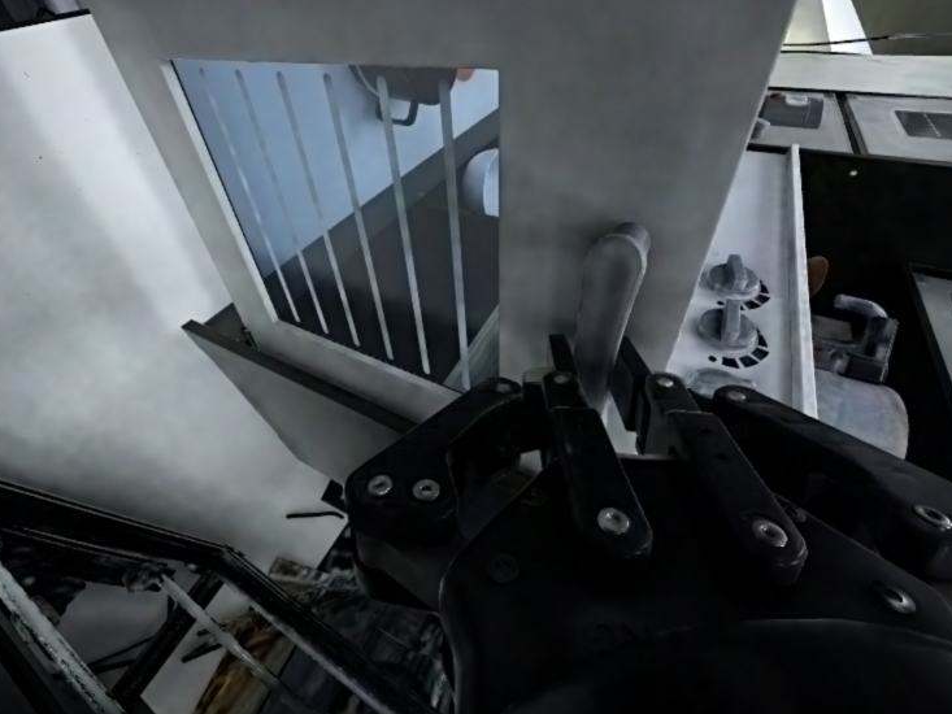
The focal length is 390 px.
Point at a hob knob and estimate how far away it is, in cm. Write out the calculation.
Pixel: (716, 331)
Edges: (704, 342), (749, 319)
Size in the image = √((749 - 704)² + (342 - 319)²) = 51 px
Actual size ≈ 4.4 cm
Depth = focal length × actual size / size in the image = 390 × 4.4 / 51 = 33.6 cm
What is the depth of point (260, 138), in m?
0.220
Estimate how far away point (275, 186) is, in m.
0.237
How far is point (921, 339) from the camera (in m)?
0.486
